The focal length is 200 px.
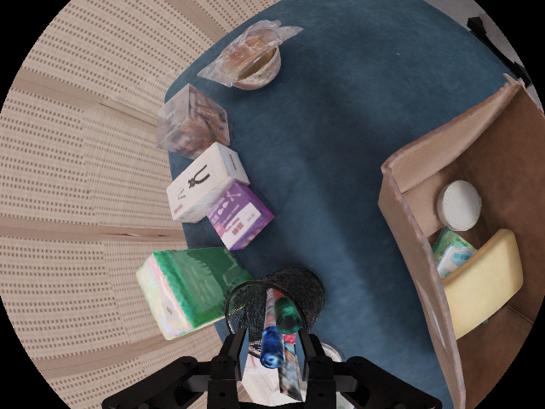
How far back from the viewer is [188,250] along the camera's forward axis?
8.86 inches

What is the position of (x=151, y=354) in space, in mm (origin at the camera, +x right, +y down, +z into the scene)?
(-506, 623, 547)

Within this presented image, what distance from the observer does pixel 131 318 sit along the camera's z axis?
0.565 meters

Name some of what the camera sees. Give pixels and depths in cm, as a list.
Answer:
- clear bag (259, 37): 23.1 cm
- black pen cup (307, 283): 19.8 cm
- yellow sponge (461, 287): 11.2 cm
- white box (188, 207): 27.6 cm
- purple small box (228, 220): 26.0 cm
- clear plastic box (182, 129): 24.7 cm

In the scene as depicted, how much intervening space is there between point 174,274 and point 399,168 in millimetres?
214

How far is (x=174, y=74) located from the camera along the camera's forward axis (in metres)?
0.645

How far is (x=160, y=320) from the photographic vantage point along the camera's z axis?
0.552 ft

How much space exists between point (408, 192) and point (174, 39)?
2.991 ft

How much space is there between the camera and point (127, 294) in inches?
23.62

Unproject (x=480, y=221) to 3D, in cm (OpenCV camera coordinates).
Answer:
(25.1, 2.1, 14.3)

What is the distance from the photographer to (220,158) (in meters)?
0.258

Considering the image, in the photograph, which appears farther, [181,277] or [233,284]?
[233,284]

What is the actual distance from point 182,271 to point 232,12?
98.6 centimetres

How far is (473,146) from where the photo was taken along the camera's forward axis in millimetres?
119

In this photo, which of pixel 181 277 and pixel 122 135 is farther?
pixel 122 135

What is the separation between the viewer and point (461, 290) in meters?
0.112

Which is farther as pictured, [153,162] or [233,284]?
[153,162]

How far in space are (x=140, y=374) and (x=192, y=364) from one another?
853mm
